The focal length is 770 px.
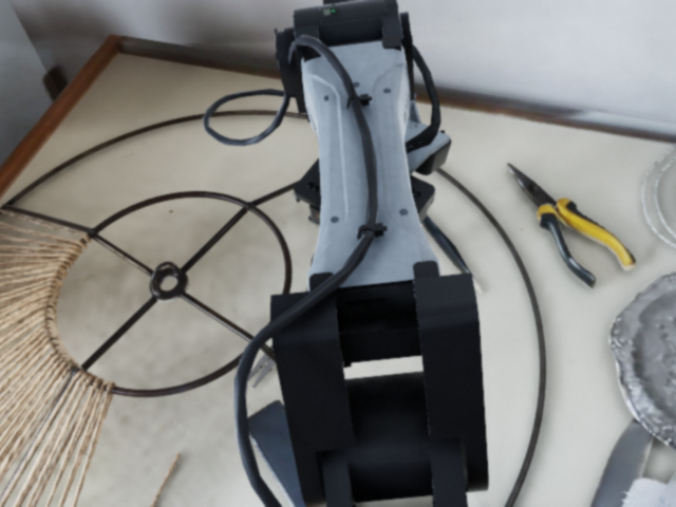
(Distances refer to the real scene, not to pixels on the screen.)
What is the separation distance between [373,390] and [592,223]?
433 millimetres

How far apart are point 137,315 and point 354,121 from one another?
29.9 cm

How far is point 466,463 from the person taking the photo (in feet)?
1.187

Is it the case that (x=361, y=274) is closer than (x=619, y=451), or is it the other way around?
(x=361, y=274)

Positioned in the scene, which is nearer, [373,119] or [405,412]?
[405,412]

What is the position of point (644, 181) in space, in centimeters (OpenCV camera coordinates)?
(31.0, -7.3, 77.0)

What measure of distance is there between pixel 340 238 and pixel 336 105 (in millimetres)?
98

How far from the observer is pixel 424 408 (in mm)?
366

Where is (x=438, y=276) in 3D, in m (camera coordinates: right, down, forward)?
(0.045, 0.010, 0.339)

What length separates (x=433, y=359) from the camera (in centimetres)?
33.5

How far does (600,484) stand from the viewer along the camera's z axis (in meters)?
0.597

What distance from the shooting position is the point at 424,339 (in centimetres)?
33.1

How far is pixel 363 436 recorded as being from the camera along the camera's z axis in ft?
1.192

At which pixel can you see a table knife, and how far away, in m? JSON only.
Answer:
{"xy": [619, 473], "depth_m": 0.600}

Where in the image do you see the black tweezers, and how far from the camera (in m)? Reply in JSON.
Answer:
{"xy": [449, 247], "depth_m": 0.753}

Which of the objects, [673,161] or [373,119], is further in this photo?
[673,161]

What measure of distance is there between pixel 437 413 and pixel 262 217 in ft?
1.177

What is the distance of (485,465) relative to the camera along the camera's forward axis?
360mm

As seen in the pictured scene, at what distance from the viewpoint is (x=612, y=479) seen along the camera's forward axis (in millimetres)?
598
